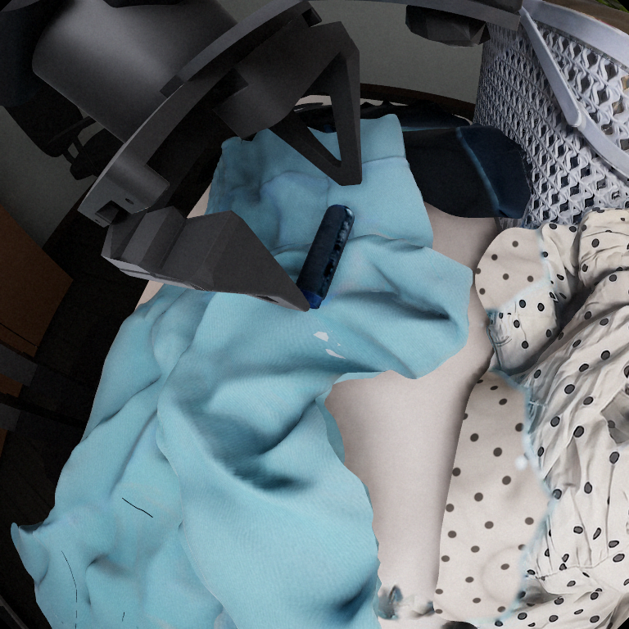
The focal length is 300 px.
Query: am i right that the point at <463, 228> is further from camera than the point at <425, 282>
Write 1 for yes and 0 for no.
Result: 1
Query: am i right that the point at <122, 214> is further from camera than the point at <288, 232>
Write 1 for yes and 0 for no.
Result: 0
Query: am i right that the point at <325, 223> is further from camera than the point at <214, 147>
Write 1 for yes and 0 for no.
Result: 0
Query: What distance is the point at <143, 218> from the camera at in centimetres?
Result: ~9.0 cm
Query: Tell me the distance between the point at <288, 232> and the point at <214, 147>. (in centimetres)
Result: ~194.4 cm
